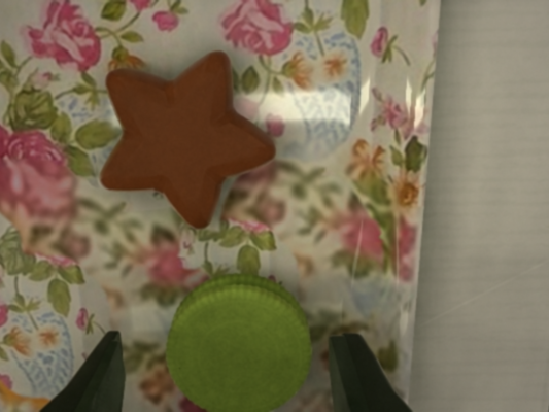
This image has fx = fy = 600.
depth from camera for the point at (520,141)
A) 0.9 inches B) 1.7 inches C) 7.0 inches D) 3.5 inches
C
What is the distance between the green round cookie at (239,353) and the brown star cookie at (174,134), measured point to point?
A) 2.7 inches B) 1.4 inches
A
Give me the direct distance from the point at (119,319) to the point at (341,184).
A) 6.3 inches B) 1.7 inches C) 3.2 inches D) 12.2 inches
C
